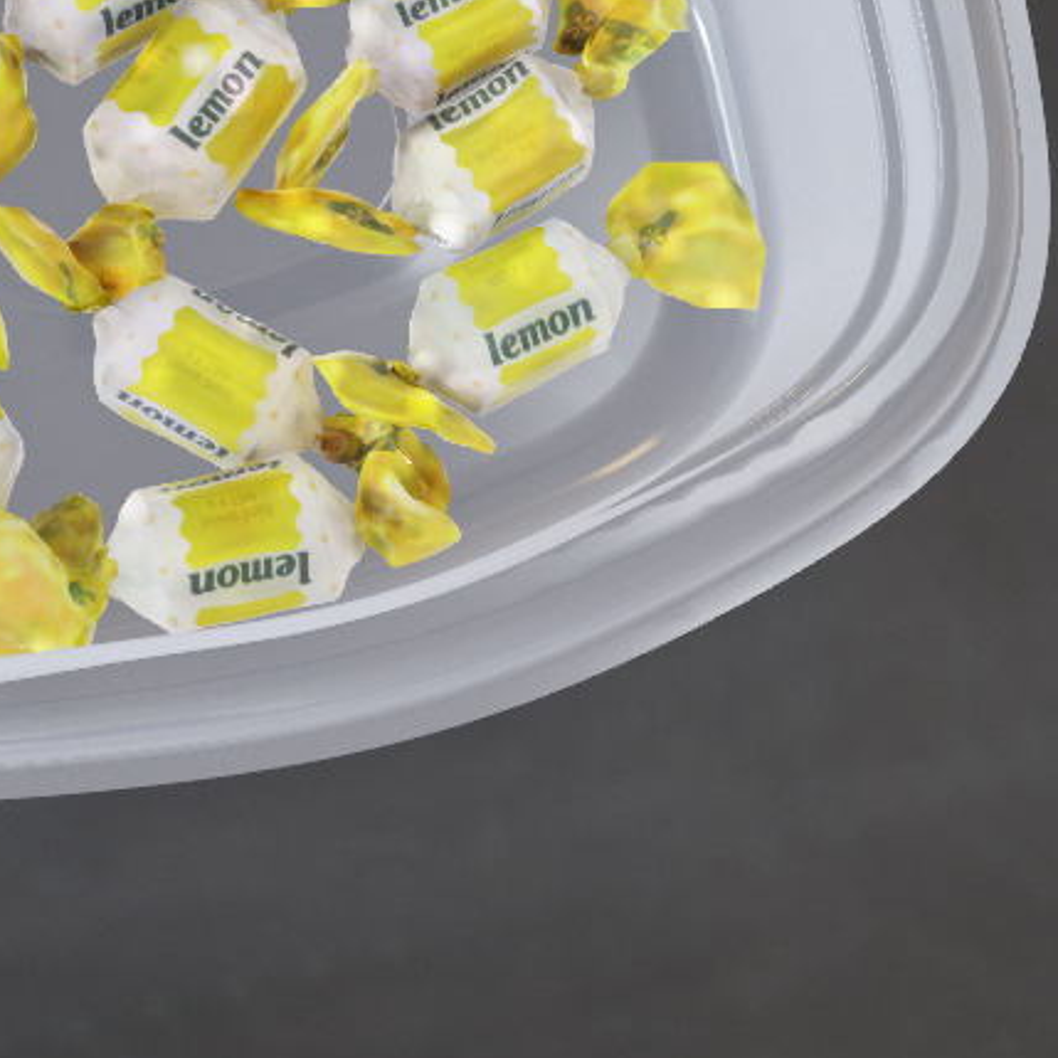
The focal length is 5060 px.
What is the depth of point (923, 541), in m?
0.565
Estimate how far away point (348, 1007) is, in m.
0.542
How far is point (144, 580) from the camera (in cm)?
53.9
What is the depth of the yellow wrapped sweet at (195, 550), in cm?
54.6
